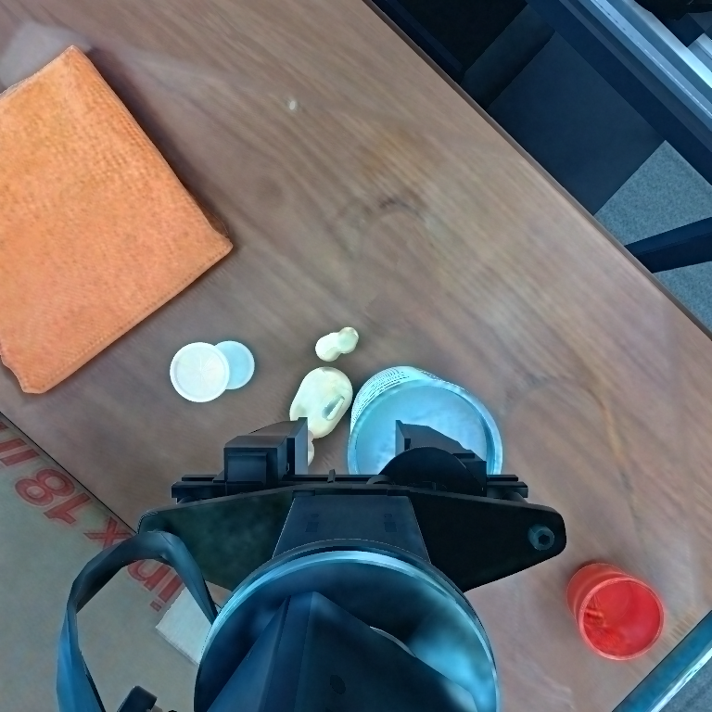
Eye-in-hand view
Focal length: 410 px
Can you tell me how I should move the hand, sideways, vertically and forward or back, to get to the white cylinder? Use millimetres. Count right and up and forward as positive.
Answer: [-77, 23, 42]
Can you tell me how I should move the hand, sideways, vertically and forward or back, to get to the small cream toy at column 336, row 390? Use millimetres. Count right and up and forward as positive.
Answer: [-9, 15, 62]
Can you tell me how I should move the hand, sideways, vertically and forward or back, to get to the red cup? Use millimetres. Positive means right and up and forward.
Answer: [159, -130, 75]
Can you tell me how I should move the hand, sideways, vertically and forward or back, to get to the spot at column 121, row 539? Use millimetres. Count right and up and forward as positive.
Answer: [-140, -78, 83]
